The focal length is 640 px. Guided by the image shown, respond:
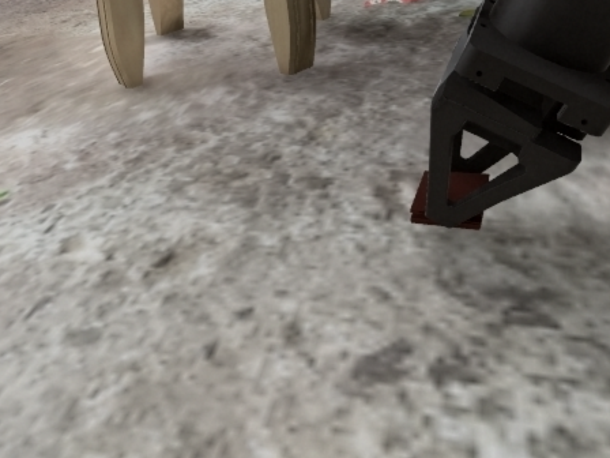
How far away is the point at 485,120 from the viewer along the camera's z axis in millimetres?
285

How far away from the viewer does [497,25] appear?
28.9 centimetres

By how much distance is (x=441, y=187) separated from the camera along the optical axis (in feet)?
1.07

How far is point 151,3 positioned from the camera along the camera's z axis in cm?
77.2

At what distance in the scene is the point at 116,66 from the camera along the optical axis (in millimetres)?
628

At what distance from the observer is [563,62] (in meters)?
0.28

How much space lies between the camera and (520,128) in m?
0.28
